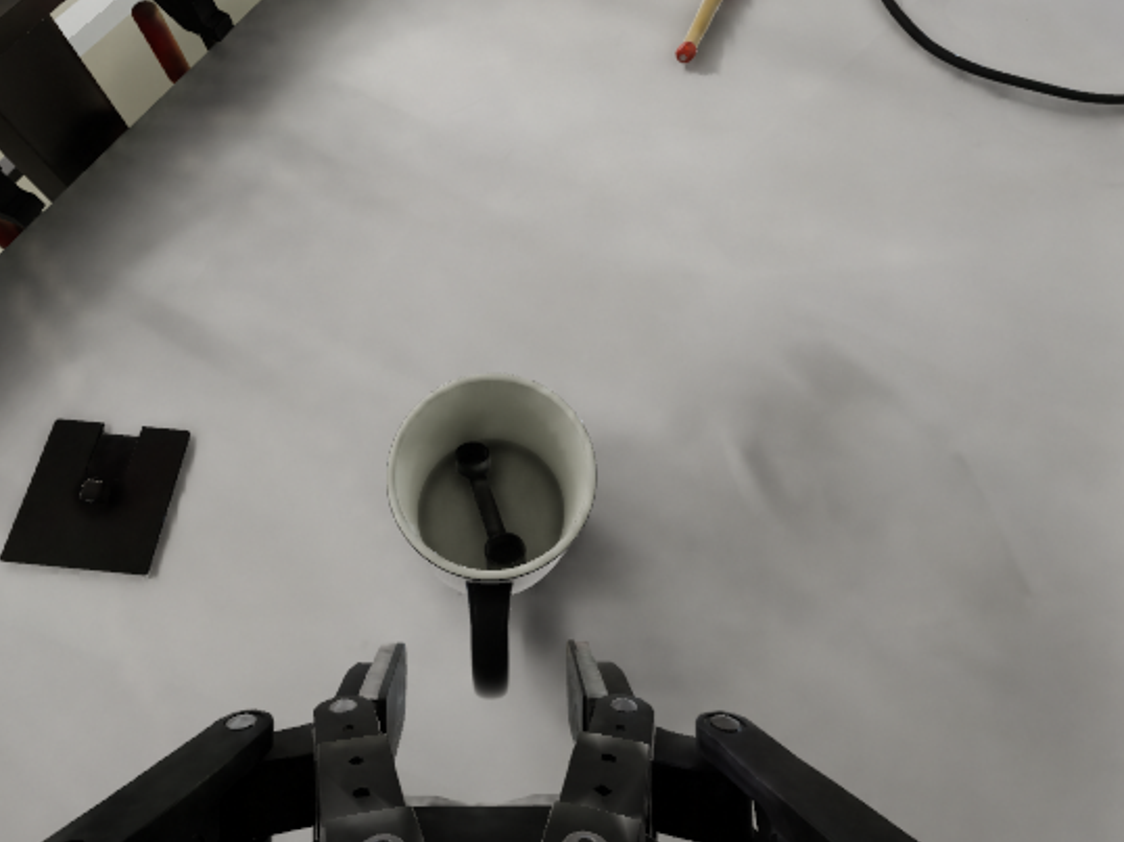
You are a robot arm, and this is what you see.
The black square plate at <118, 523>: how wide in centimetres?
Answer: 7.8 centimetres
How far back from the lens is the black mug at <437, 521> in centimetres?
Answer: 32.6 centimetres
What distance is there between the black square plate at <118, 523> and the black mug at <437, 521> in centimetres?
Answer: 16.8 centimetres
